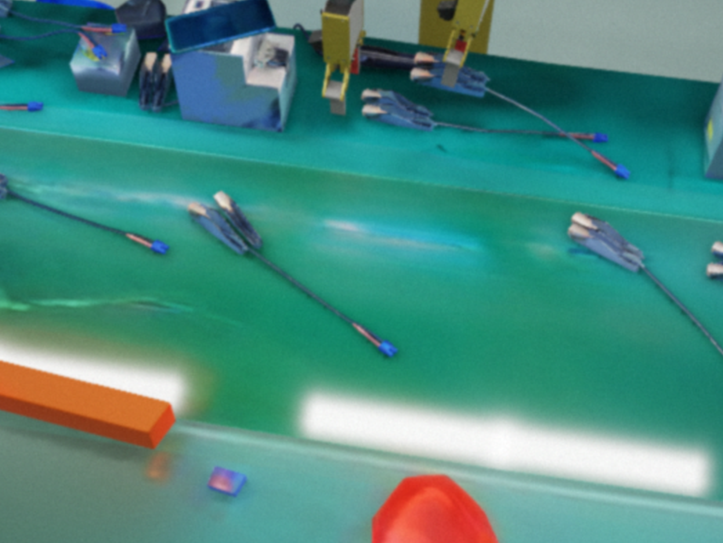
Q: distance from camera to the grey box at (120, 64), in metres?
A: Its depth is about 1.79m.
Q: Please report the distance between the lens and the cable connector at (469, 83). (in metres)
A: Roughly 1.72m from the viewpoint.
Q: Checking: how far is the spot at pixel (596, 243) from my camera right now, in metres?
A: 1.64m.
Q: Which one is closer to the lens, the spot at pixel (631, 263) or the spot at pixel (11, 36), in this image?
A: The spot at pixel (631, 263), it seems.
